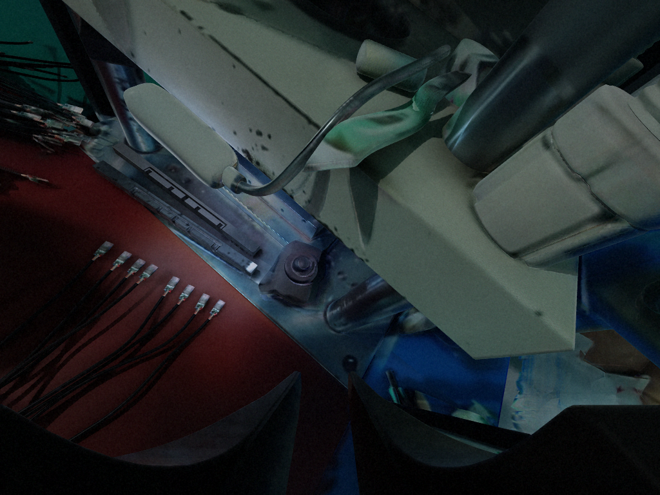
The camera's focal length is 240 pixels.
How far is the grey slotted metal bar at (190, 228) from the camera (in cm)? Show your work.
Real size ≈ 22.1 cm
Edge pixels: (95, 163), (254, 271)
Size in the image = √((254 − 95)² + (271 − 163)²) = 192 px
Distance = focal length × real size / size in the image = 240 × 22.1 / 192 = 27.6 cm
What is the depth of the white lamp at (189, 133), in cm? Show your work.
Real size ≈ 2.7 cm
Edge pixels: (171, 153), (202, 120)
Size in the image = √((202 − 171)² + (153 − 120)²) = 45 px
Distance = focal length × real size / size in the image = 240 × 2.7 / 45 = 14.4 cm
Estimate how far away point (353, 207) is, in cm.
12.1
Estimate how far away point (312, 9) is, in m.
0.155
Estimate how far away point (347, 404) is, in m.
0.275
